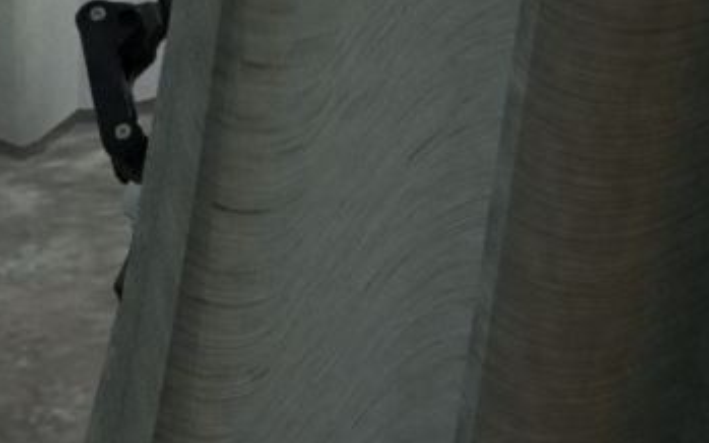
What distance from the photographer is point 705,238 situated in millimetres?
472

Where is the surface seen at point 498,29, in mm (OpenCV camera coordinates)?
(45, -60, 706)

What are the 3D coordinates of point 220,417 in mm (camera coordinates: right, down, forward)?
(-38, 55, 643)

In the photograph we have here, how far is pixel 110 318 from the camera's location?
268.3 centimetres

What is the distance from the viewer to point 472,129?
0.729 m

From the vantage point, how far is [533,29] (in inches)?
16.97

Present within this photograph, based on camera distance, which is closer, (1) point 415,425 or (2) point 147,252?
(2) point 147,252

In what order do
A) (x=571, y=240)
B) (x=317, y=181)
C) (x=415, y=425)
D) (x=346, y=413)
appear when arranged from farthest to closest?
(x=415, y=425)
(x=346, y=413)
(x=317, y=181)
(x=571, y=240)

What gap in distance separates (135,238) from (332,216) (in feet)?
0.187

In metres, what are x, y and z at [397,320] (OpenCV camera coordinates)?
(0.014, 0.033, 0.760)

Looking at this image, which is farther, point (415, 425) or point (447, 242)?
point (415, 425)

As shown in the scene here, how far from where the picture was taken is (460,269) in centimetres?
77.5

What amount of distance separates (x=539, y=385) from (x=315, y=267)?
0.183m

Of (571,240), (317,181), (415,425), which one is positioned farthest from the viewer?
(415,425)

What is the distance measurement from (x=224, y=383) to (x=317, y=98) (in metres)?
0.095

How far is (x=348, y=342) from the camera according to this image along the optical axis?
2.350 feet

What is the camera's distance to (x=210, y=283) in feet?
2.007

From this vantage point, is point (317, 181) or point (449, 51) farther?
point (449, 51)

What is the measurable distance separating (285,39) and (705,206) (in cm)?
13.8

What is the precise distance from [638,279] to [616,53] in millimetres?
59

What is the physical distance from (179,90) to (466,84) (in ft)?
0.492

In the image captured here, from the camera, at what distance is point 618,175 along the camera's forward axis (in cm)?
44.2

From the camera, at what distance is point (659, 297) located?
47.2 centimetres
